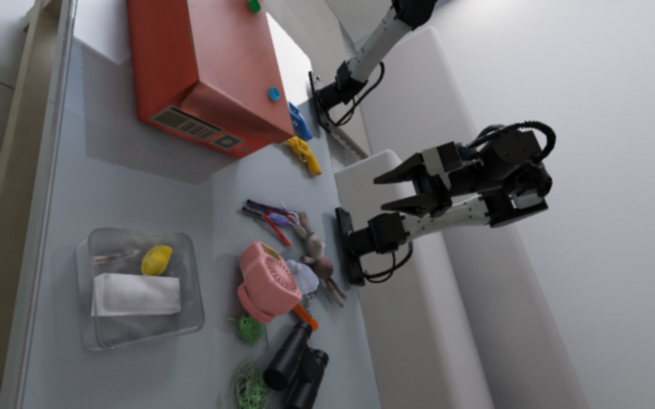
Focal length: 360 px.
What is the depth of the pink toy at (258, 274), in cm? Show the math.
Real size ≈ 11.2 cm
Edge pixels: (245, 249), (281, 315)
Apparent size = √((281 − 245)² + (315 − 249)²) = 75 px
Distance from the camera = focal length × real size / apparent size = 360 × 11.2 / 75 = 53.8 cm
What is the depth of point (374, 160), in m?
2.008
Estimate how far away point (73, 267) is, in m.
0.357
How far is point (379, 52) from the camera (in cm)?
93.1
